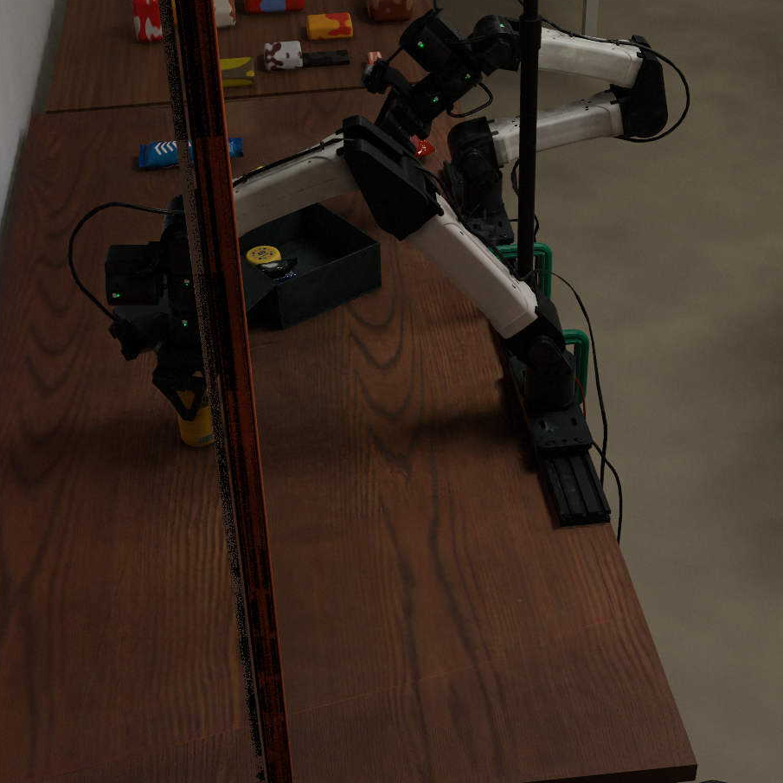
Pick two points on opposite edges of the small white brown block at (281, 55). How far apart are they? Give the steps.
Real size ≈ 7.3 cm
Endpoints: (264, 57), (301, 54)
Size in pixels = √((301 - 264)² + (57 - 54)²) = 37 px
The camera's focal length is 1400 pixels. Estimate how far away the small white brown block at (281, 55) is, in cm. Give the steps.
Depth = focal length × real size / size in pixels = 1400 × 7.3 / 37 = 276.2 cm
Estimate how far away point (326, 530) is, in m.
1.662
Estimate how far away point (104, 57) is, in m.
2.841
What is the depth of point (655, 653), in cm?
148.2
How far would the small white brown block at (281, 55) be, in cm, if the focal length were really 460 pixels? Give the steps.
Depth = focal length × real size / size in pixels = 460 × 7.3 / 37 = 90.8 cm
